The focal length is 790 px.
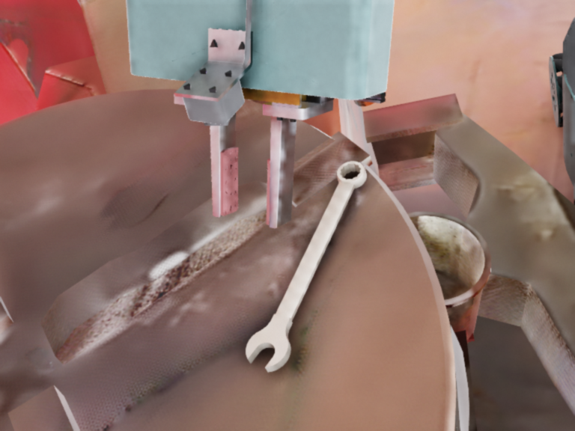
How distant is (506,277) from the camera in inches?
37.56

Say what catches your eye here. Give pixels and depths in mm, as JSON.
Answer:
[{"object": "silver wrench", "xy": [281, 341], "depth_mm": 473}]

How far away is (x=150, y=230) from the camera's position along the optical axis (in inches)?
22.49

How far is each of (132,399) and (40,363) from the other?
3.12 inches

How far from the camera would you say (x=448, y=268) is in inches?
35.56

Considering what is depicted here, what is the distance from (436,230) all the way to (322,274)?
395 millimetres

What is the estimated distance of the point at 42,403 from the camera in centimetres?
47.9

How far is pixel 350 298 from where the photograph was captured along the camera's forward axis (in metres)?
0.487

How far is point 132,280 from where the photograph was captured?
0.513 meters

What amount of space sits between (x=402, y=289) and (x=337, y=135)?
15.3 centimetres

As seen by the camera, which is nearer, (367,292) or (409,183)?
(367,292)

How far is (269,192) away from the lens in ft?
1.495

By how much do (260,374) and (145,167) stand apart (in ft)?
0.713

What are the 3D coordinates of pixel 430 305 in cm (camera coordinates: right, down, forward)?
(8.4, 5.3, 46.8)

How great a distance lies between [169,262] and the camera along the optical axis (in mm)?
520

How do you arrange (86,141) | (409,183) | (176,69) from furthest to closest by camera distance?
(409,183) > (86,141) > (176,69)

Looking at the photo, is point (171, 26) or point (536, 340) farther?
point (536, 340)

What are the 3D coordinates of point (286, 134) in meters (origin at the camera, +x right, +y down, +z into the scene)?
(-0.001, -0.046, 0.447)
